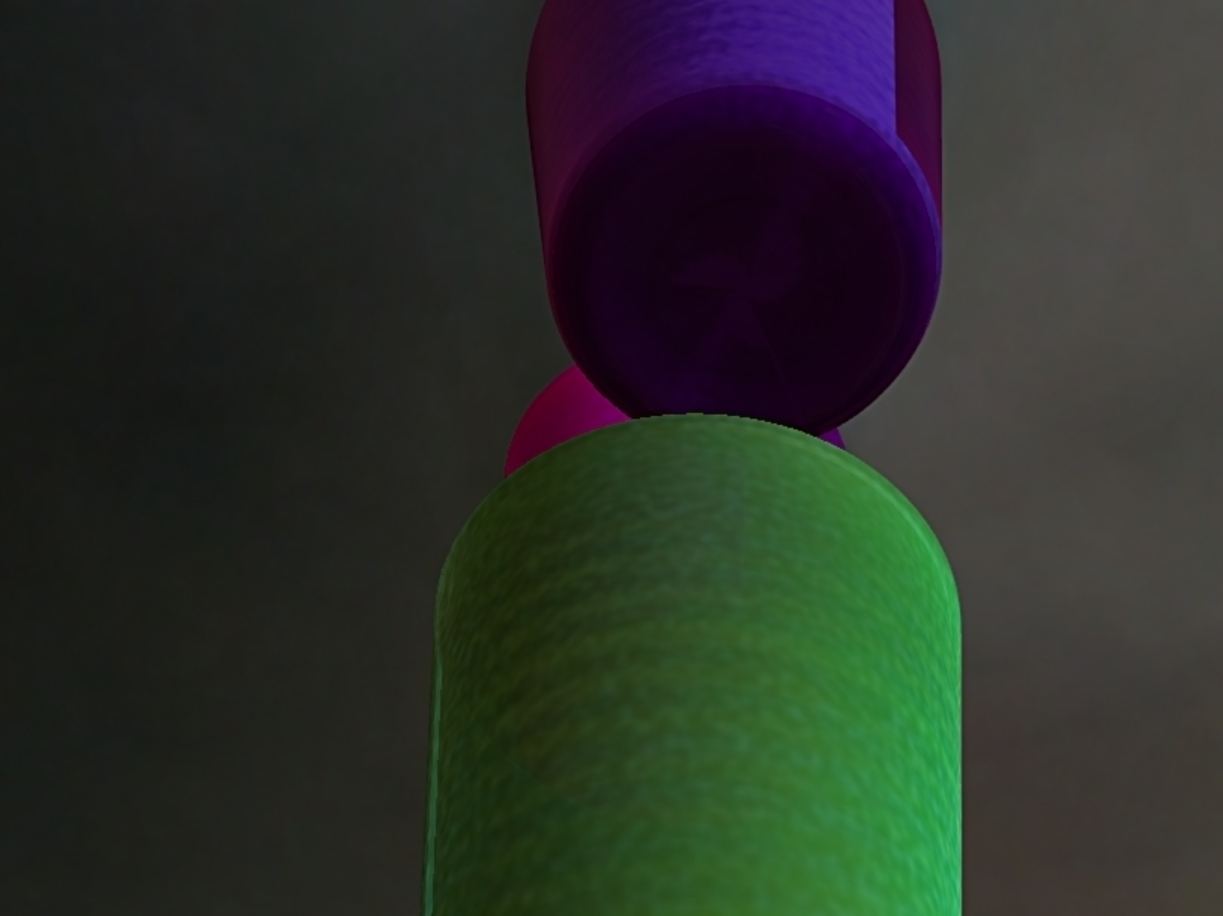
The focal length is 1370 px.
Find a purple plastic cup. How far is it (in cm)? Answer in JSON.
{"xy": [779, 155], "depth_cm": 17.3}
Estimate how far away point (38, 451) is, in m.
0.294
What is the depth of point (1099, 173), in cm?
25.8
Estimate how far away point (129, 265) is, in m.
0.269
